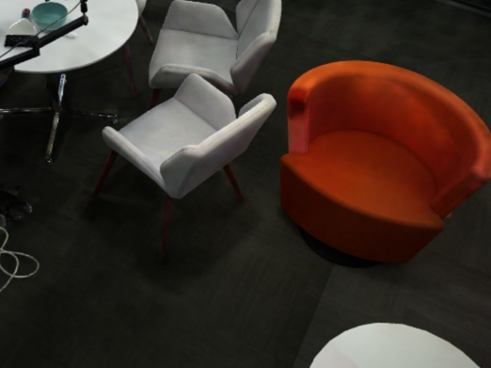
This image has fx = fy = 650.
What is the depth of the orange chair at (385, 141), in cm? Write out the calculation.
Actual size ≈ 95.1 cm
Opposite edges: (385, 64), (385, 262)
Apparent size = 262 - 64 = 198 px
Depth = focal length * actual size / apparent size = 650 * 95.1 / 198 = 312.2 cm
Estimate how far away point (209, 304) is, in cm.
302.6
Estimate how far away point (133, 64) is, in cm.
414.7
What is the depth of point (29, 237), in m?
3.213
